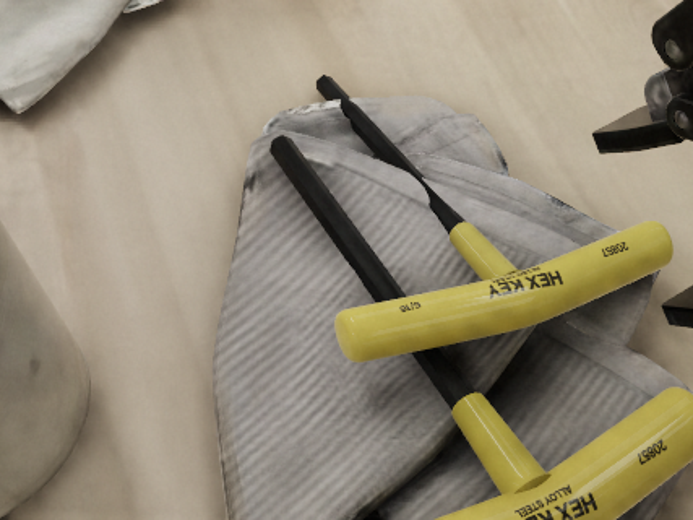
(1) The spot at pixel x=114, y=8 nearer to the lens than the spot at pixel x=510, y=350?
A: Yes
B: No
Solution: B
(2) I need to know which of the spot at pixel x=43, y=199 and the spot at pixel x=422, y=317 is farther from the camera.
A: the spot at pixel x=422, y=317
B: the spot at pixel x=43, y=199
Solution: B
(3) If you measured from the camera, would the spot at pixel x=255, y=247 or the spot at pixel x=365, y=340 be closer?
A: the spot at pixel x=365, y=340
B: the spot at pixel x=255, y=247
Solution: A
(4) Compute the depth of the spot at pixel x=289, y=129 in camera coordinates.
A: 1332 millimeters
B: 479 millimeters
C: 2221 millimeters
D: 799 millimeters
Solution: B
(5) Please determine how far apart the spot at pixel x=114, y=8 and the spot at pixel x=43, y=199 are.
A: 32 millimeters
B: 199 millimeters
C: 109 millimeters
D: 59 millimeters
Solution: C
(6) how far is the spot at pixel x=365, y=340 from the spot at pixel x=510, y=350 in real life
A: 56 millimeters
B: 28 millimeters
Solution: A
